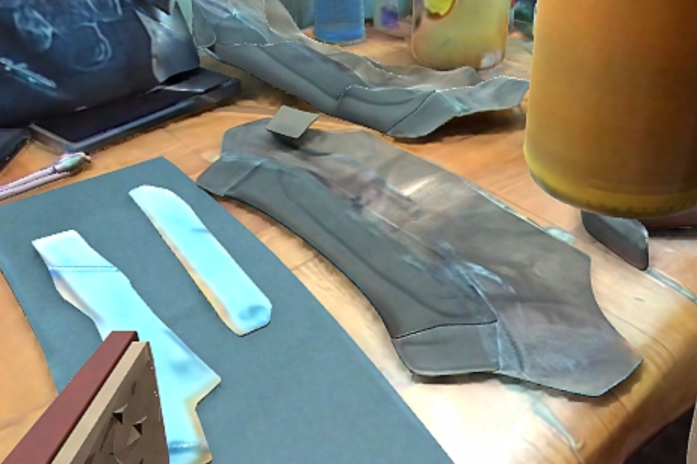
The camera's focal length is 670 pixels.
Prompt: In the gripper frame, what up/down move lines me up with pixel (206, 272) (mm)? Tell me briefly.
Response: It's 137 millimetres down.

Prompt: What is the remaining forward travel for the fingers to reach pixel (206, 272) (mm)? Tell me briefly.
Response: About 281 millimetres, forward only.

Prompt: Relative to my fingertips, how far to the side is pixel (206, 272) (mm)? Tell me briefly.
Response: About 129 millimetres left, I think.

